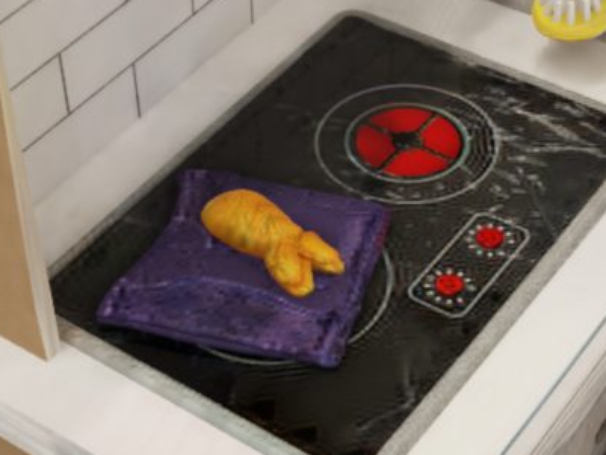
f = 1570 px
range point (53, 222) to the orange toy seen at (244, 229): 10.2 cm
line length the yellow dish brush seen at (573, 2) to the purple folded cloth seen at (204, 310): 25.0 cm
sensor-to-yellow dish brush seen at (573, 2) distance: 78.4 cm
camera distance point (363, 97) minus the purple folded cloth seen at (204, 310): 12.0 cm
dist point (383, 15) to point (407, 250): 18.8 cm
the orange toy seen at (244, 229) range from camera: 71.0 cm
